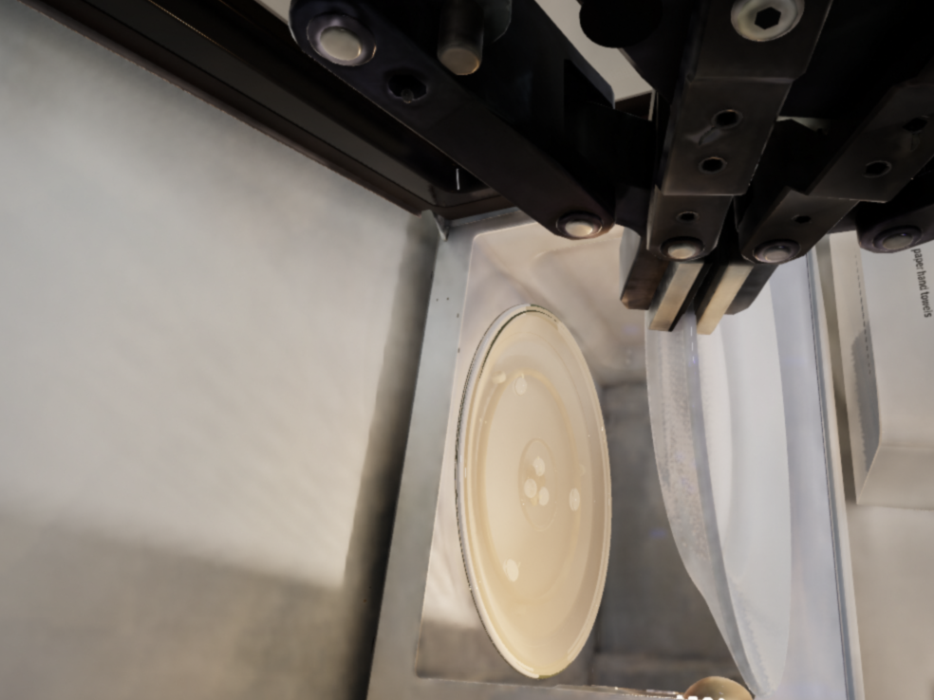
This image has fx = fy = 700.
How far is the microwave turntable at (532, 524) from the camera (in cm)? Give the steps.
Real size ~ 25.7 cm
Opposite edges: (532, 304), (532, 679)
Size in pixels = 679 - 304 = 375 px
Depth = focal length * real size / size in pixels = 700 * 25.7 / 375 = 48.0 cm
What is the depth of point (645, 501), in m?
0.641
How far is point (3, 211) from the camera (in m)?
0.247
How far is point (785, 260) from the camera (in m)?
0.123
